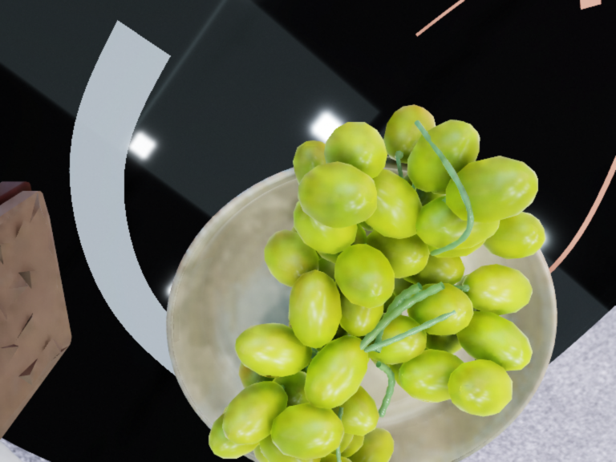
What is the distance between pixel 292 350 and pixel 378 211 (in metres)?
0.063

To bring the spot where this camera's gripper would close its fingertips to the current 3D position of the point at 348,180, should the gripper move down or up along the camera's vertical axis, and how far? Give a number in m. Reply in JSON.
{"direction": "up", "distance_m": 0.020}

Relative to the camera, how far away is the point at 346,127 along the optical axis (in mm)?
181

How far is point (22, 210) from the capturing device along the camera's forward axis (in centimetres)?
6.3

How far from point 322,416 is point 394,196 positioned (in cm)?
8.6

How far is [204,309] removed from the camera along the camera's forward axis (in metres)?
0.302

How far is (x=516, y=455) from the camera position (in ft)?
2.802

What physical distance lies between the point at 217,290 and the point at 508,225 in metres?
0.158

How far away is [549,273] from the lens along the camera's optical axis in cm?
26.1

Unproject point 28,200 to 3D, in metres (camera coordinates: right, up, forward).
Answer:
(-0.033, 0.004, 0.064)

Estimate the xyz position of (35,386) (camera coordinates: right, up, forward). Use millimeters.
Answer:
(-33, -19, 66)

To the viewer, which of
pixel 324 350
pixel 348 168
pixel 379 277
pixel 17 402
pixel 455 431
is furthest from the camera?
pixel 455 431

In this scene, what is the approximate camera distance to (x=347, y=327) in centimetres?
21.1

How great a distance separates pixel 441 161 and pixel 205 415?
200 millimetres

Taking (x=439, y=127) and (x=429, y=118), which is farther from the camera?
(x=429, y=118)

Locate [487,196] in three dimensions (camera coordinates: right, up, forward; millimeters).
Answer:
(54, 11, 165)

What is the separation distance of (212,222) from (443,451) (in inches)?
7.42

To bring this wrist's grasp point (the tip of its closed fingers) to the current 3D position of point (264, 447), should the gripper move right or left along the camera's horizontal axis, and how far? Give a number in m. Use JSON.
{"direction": "left", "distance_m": 0.023}

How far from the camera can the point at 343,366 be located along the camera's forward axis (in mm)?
204

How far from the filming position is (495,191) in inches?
6.42

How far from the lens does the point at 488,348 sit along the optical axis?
210 millimetres

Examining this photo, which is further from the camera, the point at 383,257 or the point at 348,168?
the point at 383,257

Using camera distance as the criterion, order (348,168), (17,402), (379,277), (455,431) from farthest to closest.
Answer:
(455,431), (379,277), (348,168), (17,402)

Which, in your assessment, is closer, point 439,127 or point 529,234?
point 439,127

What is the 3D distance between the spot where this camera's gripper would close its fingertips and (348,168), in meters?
0.096

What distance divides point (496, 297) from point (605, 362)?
2.258ft

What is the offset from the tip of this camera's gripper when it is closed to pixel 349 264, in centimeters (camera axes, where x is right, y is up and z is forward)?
(0.9, -0.7, 12.1)
